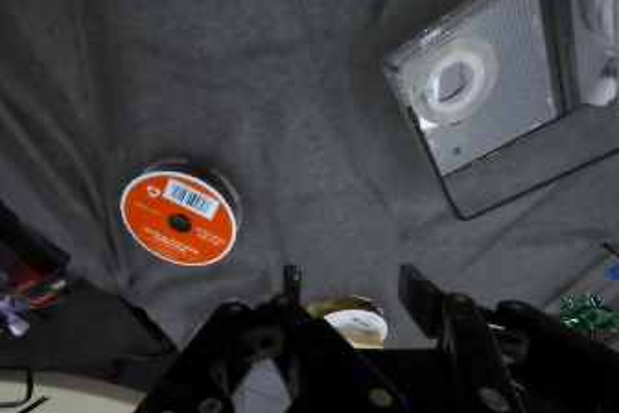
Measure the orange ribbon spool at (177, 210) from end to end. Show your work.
Actual span ≈ 9.7 cm
Edge pixels: (123, 192), (237, 230)
Span in pixels = √((237 - 123)² + (230 - 192)²) = 120 px
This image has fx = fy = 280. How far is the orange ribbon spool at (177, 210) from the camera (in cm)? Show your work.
Depth = focal length × actual span / span in pixels = 280 × 9.7 / 120 = 22.6 cm
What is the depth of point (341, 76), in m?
0.21
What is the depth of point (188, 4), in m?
0.18
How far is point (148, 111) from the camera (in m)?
0.22
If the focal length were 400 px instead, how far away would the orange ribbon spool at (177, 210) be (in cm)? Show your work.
Depth = focal length × actual span / span in pixels = 400 × 9.7 / 120 = 32.3 cm
